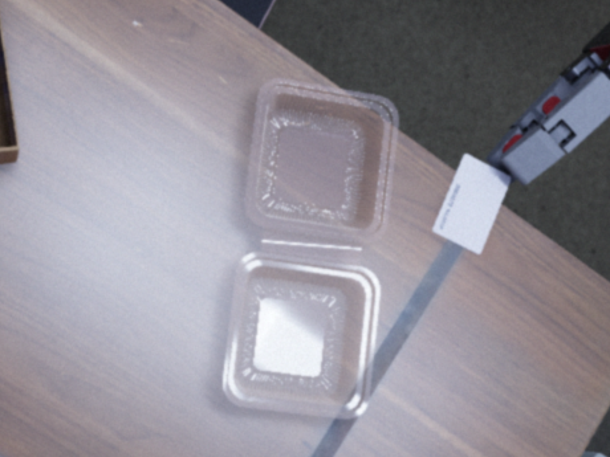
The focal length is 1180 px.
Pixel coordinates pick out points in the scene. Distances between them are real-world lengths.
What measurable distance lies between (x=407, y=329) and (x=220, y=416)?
19.8 cm

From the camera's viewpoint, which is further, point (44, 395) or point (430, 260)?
point (430, 260)

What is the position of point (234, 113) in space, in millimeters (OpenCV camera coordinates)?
(-66, -108, 1107)

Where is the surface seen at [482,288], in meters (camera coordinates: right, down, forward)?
(0.171, 0.058, 1.151)

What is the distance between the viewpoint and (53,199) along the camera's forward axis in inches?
41.45

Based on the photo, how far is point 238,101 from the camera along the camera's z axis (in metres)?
1.109

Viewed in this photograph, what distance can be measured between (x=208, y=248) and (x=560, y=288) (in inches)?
13.87

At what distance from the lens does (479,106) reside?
2.129 meters

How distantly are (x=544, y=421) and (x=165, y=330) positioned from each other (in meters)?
0.380

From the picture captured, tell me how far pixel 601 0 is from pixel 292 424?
140.1 cm

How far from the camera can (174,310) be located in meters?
1.070

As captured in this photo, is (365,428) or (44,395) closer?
(44,395)

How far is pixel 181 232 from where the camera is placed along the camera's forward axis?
1.080 m

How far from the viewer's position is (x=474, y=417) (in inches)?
44.59

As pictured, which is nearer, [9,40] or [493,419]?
[9,40]

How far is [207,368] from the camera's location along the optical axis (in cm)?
107.1

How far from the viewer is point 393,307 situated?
1.125 m

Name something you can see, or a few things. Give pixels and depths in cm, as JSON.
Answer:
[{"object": "clear clamshell container", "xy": [300, 366], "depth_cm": 109.2}, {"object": "white card", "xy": [479, 180], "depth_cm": 116.1}]
